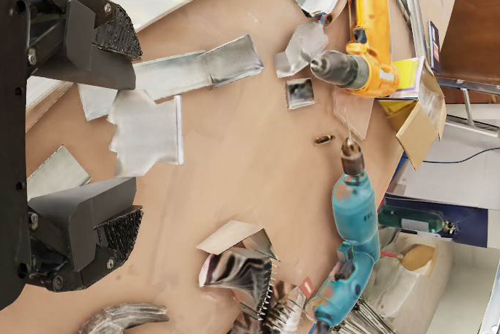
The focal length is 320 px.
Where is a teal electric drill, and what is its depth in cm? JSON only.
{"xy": [363, 246], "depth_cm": 44.8}
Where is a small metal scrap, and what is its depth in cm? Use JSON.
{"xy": [143, 126], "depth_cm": 18.6}
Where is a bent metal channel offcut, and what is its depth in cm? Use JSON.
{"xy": [226, 69], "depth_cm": 29.9}
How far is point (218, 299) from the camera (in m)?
0.333
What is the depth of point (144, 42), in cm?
26.5
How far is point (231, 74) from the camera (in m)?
0.300
